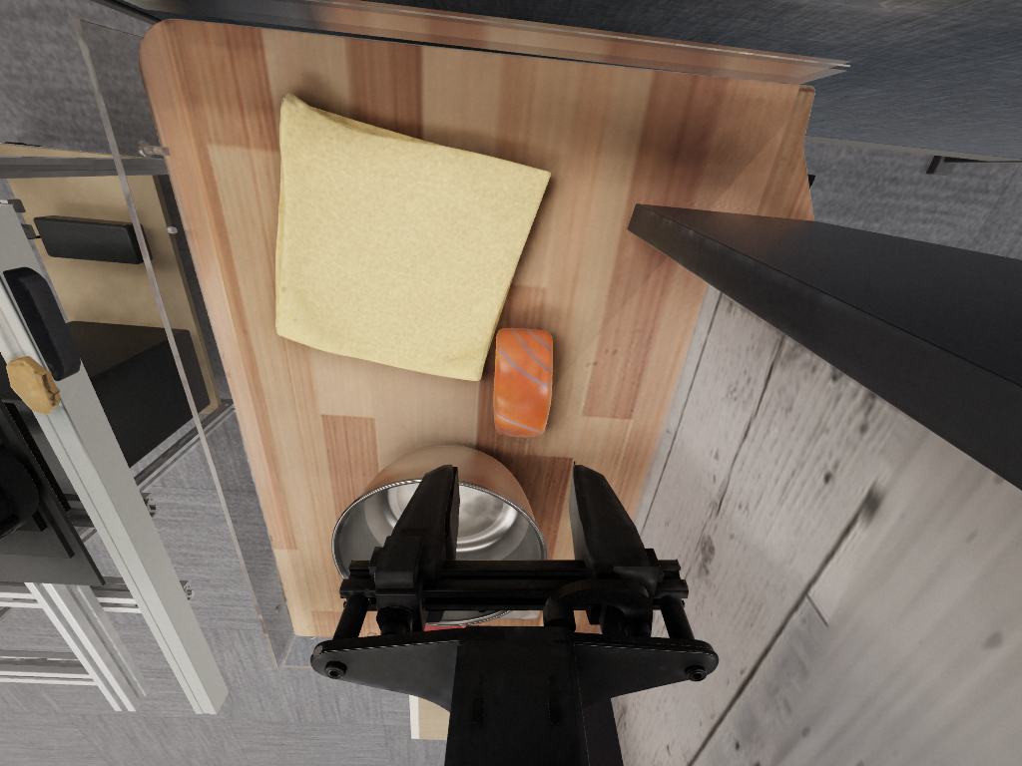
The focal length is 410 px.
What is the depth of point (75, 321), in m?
0.730
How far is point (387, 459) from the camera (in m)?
0.248
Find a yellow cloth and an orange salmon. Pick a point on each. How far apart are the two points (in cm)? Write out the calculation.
Yellow cloth: at (425, 255), depth ~ 18.4 cm
Orange salmon: at (522, 414), depth ~ 20.3 cm
Gap in the image plane ~ 8.5 cm
Depth gap = 20.3 - 18.4 = 1.9 cm
Distance = sqrt(gap in the image plane**2 + depth gap**2) = sqrt(8.5**2 + 1.9**2) = 8.7 cm
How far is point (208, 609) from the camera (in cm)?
127.0
